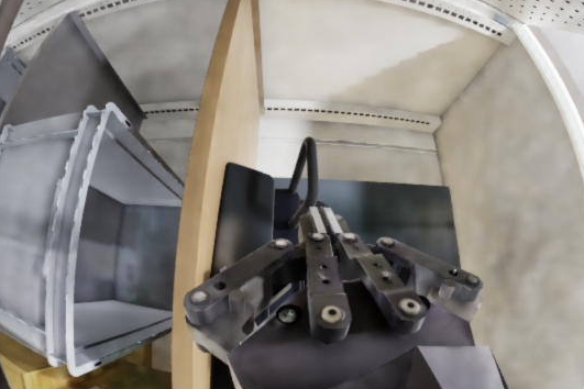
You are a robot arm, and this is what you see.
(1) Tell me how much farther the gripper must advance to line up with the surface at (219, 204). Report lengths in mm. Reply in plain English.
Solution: The gripper's remaining advance to be level with the surface at (219, 204) is 158 mm.
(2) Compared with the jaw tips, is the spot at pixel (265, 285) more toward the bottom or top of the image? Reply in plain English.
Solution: The spot at pixel (265, 285) is nearer the bottom of the image than the jaw tips.
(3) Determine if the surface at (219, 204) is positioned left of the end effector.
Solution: yes
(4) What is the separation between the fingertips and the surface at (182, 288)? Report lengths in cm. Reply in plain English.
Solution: The straight-line distance between the gripper tips and the surface at (182, 288) is 15.5 cm.
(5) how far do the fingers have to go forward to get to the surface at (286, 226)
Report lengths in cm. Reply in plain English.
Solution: In the pointing direction, the distance still to close between the jaws and the surface at (286, 226) is 20.2 cm.
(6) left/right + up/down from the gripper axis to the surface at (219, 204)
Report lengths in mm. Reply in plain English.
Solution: The in-plane displacement from the gripper axis to the surface at (219, 204) amounts to 100 mm left and 57 mm down.
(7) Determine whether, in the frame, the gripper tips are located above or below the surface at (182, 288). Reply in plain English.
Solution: In the frame, the gripper tips are above the surface at (182, 288).
